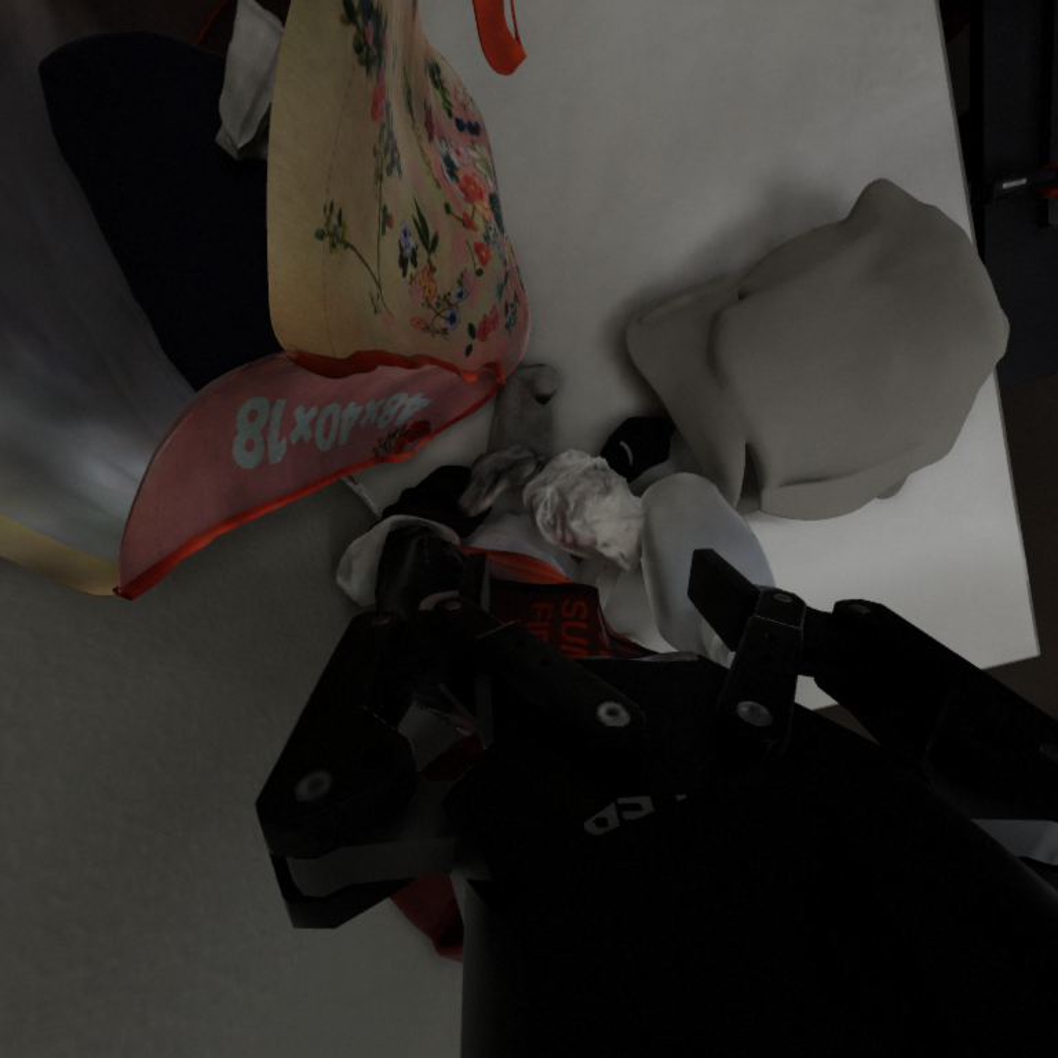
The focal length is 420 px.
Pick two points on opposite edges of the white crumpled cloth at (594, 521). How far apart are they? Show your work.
Real span ≈ 15.3 cm
Edges: (547, 464), (633, 568)
Span in the image = √((633 - 547)² + (568 - 464)²) = 135 px
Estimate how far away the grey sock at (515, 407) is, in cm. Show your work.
Real span ≈ 7.4 cm
Edges: (494, 404), (552, 414)
Span in the image = √((552 - 494)² + (414 - 404)²) = 59 px
Depth = focal length × real span / span in the image = 420 × 7.4 / 59 = 52.7 cm
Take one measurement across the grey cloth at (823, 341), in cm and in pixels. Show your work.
Real span ≈ 28.3 cm
Edges: (772, 249), (902, 484)
Span in the image = √((902 - 772)² + (484 - 249)²) = 269 px
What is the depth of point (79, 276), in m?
0.349
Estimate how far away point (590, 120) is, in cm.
42.5
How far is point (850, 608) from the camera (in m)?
0.114
